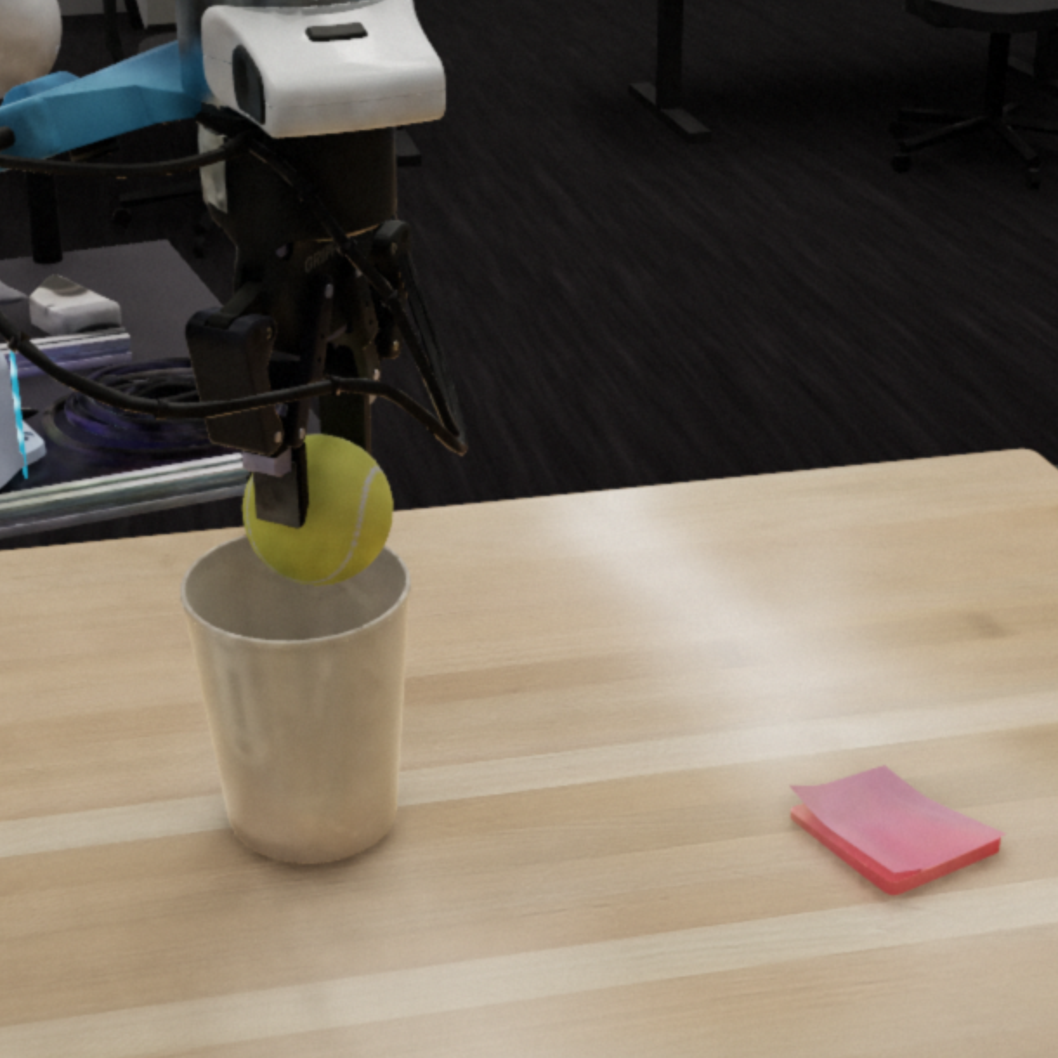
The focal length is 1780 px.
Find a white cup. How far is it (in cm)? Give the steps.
Position in the image: (292, 672)
Edges: (203, 694), (402, 706)
Span in pixels = √((402 − 203)² + (706 − 694)²) = 199 px
Physical span ≈ 8.6 cm
Depth = focal length × physical span ÷ span in pixels = 1780 × 8.6 ÷ 199 = 76.9 cm
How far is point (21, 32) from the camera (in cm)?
119.5
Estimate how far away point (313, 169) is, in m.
0.659
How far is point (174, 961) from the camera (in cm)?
72.4
